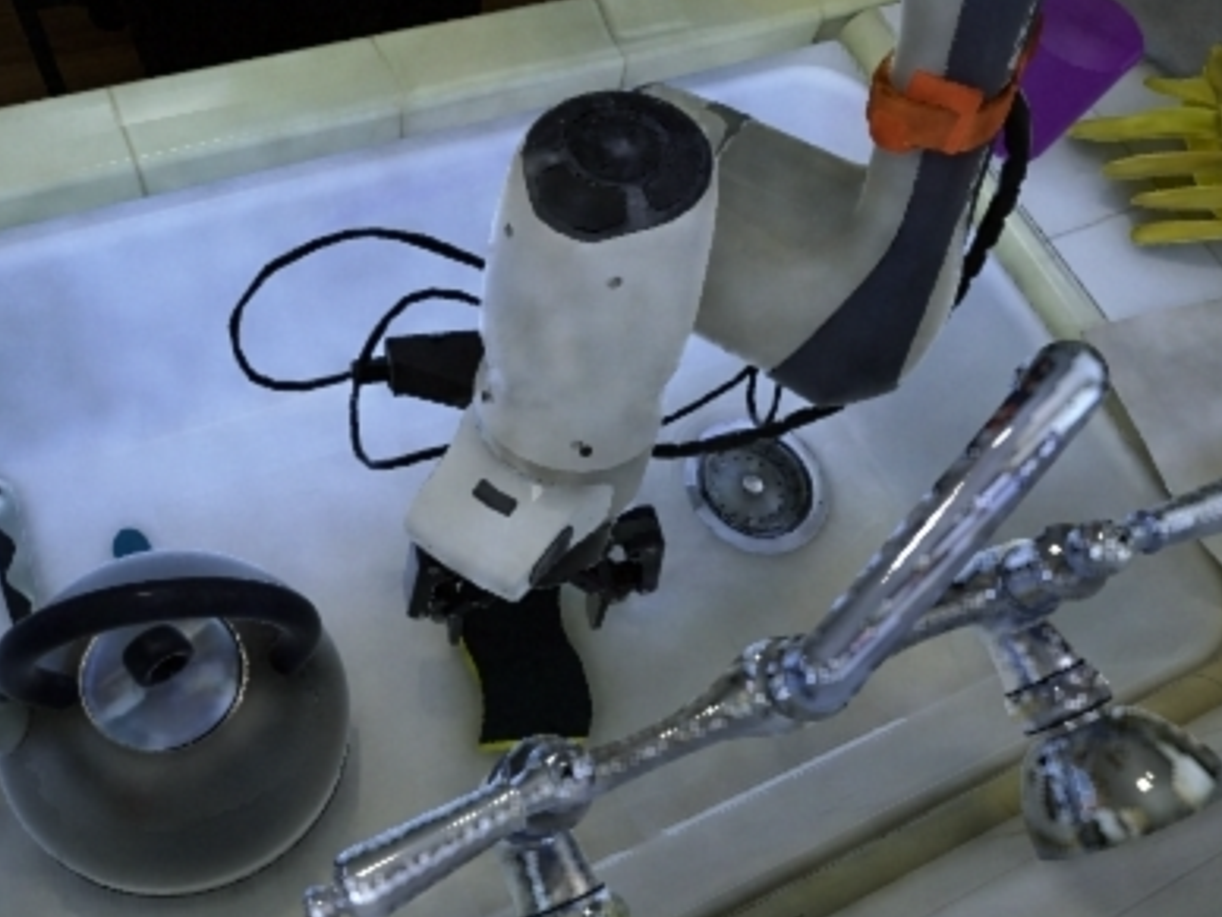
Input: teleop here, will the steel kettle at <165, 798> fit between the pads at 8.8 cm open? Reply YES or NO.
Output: NO
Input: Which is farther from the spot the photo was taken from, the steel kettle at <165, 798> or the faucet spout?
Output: The steel kettle is the more distant one.
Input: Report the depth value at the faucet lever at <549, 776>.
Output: Maybe 25.7 cm.
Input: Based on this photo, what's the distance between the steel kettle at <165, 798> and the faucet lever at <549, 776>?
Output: My estimate is 28.6 cm.
